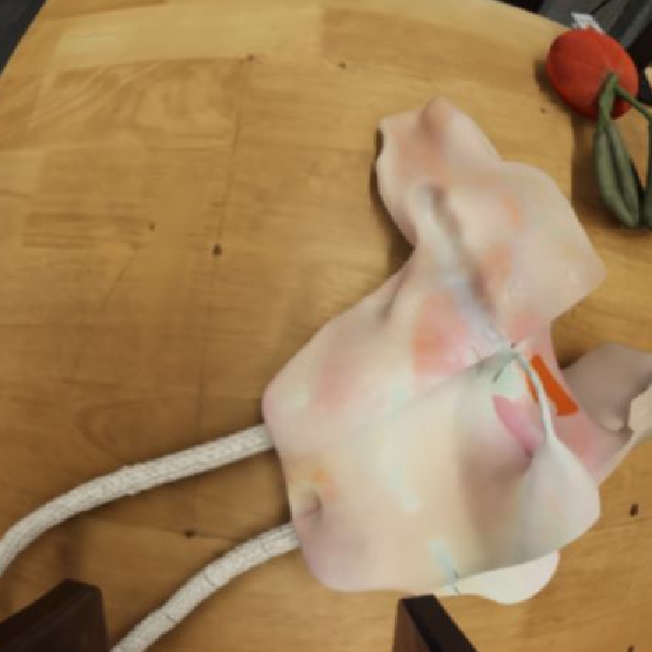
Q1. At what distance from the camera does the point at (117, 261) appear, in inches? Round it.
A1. 8 inches

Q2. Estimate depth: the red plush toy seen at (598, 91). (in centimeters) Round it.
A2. 23 centimeters

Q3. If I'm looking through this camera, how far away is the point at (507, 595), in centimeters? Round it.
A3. 16 centimeters

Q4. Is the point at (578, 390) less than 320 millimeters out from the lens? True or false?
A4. True

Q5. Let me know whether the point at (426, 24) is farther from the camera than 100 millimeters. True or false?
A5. True

